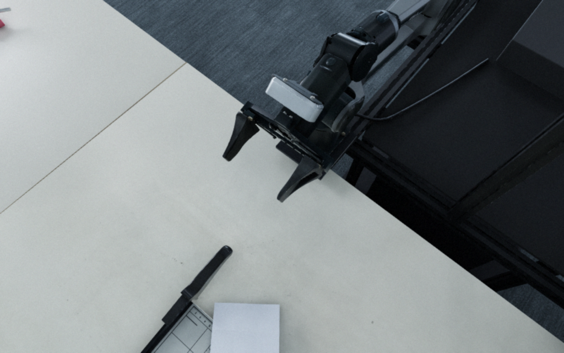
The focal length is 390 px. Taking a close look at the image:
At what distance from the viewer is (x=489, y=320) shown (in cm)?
65.7

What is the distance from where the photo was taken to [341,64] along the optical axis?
0.556m

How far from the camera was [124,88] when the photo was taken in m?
0.840

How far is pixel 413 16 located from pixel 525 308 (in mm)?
1233

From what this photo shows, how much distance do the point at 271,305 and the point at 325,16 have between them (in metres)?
1.667

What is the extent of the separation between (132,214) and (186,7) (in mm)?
1551

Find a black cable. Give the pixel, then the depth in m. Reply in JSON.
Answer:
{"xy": [424, 99], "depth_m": 0.832}

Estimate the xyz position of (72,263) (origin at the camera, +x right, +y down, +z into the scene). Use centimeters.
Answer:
(-36.7, 15.3, 68.3)

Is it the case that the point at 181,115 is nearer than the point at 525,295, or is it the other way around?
the point at 181,115

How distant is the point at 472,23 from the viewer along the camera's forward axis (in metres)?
0.940

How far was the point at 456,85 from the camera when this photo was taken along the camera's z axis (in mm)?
863

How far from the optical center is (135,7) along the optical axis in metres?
1.949

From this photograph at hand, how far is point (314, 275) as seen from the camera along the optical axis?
68.2cm

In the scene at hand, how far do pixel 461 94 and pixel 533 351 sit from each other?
20.22 inches

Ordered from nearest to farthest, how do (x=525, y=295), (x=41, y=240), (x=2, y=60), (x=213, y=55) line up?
1. (x=41, y=240)
2. (x=2, y=60)
3. (x=525, y=295)
4. (x=213, y=55)

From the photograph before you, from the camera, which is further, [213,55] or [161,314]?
[213,55]

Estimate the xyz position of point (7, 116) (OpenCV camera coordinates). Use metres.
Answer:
(-0.568, -0.125, 0.807)

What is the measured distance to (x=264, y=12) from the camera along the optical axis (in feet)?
6.398
